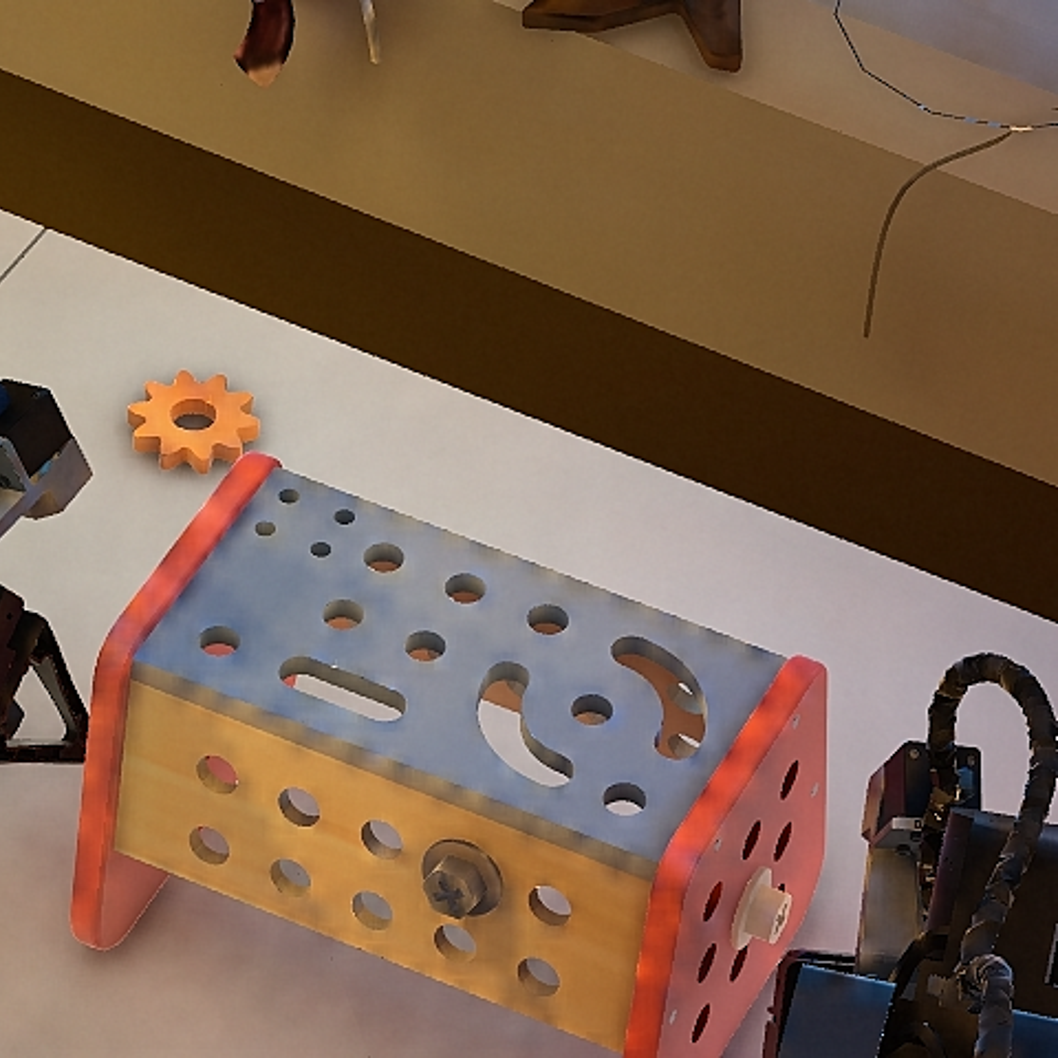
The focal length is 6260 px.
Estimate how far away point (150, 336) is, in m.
2.709
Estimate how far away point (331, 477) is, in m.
2.648
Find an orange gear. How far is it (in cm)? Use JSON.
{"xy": [188, 393], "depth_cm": 266.9}
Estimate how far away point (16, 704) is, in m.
2.492
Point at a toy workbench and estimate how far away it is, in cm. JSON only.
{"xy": [598, 717], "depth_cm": 244.5}
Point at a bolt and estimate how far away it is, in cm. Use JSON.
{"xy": [461, 869], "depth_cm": 231.8}
